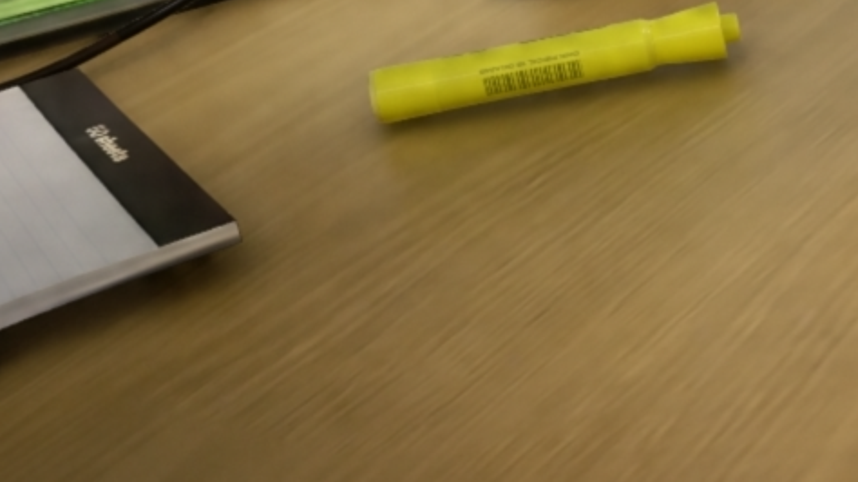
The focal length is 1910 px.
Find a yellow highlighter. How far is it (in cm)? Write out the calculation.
Position in the image: (395, 84)
Edges: (371, 98), (653, 41)
Apparent span = sqrt((653 - 371)^2 + (98 - 41)^2) = 288 px
Real span: about 9.2 cm
Distance = focal length * real span / apparent span = 1910 * 9.2 / 288 = 61.0 cm
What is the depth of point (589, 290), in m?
0.49
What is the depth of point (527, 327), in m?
0.48
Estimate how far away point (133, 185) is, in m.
0.57
